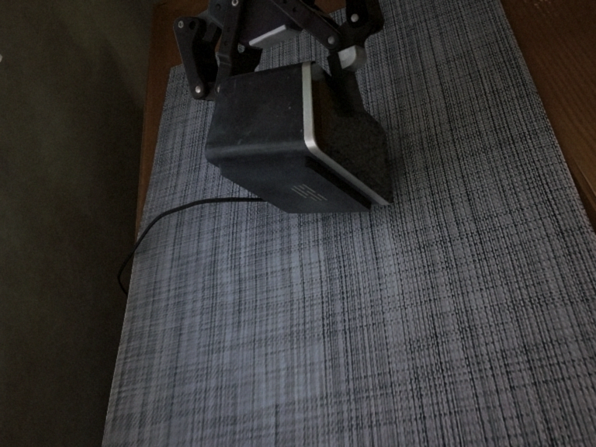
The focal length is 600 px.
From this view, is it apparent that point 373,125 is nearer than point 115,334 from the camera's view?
Yes

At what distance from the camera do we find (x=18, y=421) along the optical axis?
1.407 feet

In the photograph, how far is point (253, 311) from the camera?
16.35 inches

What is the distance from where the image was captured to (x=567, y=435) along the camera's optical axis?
0.978 ft

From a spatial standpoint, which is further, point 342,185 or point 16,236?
point 16,236

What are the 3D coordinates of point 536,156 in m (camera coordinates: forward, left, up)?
(0.403, -0.161, 0.045)

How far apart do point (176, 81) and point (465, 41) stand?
0.293 metres

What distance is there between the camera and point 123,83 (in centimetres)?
78.2

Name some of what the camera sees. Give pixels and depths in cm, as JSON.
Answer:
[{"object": "power cord", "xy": [132, 251], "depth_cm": 48.8}, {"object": "black alarm clock", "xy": [295, 119], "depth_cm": 33.4}]

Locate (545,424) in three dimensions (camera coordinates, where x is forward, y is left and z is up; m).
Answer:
(0.305, -0.127, -0.103)

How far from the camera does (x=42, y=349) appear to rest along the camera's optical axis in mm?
476

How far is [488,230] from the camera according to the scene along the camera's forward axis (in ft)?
1.262

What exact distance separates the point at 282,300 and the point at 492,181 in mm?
164

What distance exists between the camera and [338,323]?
385mm

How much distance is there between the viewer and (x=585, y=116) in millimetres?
411

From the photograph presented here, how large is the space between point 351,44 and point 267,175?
0.309ft

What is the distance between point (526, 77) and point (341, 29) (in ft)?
0.550

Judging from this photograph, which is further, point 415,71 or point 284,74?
point 415,71
